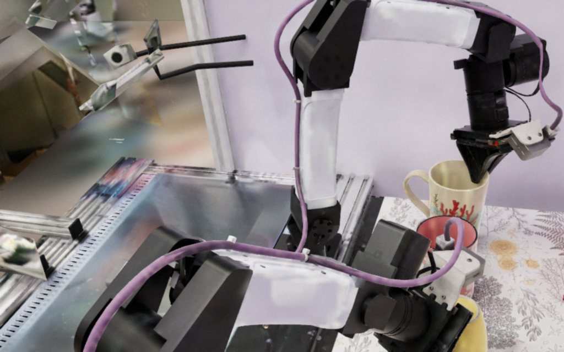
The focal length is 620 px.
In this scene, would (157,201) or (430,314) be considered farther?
(157,201)

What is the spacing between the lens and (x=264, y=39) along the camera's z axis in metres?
1.187

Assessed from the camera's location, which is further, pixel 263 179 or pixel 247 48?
pixel 263 179

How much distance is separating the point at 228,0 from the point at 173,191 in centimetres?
41.5

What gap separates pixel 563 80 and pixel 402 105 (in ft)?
0.913

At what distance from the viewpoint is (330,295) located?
57.6 centimetres

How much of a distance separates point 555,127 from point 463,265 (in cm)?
27.4

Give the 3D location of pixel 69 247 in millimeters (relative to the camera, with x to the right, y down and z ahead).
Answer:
(-410, 139, 1200)

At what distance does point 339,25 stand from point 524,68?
31.8 centimetres

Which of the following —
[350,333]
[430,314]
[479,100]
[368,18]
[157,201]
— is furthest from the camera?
[157,201]

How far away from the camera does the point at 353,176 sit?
1293 millimetres

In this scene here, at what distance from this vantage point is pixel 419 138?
3.918 feet

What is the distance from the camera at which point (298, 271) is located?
54.1cm

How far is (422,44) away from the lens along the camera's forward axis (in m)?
1.090

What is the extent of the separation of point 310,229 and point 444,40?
1.107 feet

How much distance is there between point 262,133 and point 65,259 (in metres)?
0.464

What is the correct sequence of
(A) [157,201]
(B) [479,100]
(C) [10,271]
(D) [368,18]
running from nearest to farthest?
(D) [368,18] → (B) [479,100] → (C) [10,271] → (A) [157,201]

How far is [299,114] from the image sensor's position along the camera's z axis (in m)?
0.889

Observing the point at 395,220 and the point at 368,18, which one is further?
the point at 395,220

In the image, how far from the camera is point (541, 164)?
1141 mm

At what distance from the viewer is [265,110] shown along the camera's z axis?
1276 millimetres

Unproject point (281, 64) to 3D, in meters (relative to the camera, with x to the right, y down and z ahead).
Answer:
(0.000, -0.150, 0.832)

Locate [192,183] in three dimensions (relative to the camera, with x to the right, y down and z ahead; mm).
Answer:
(-192, 17, 1334)
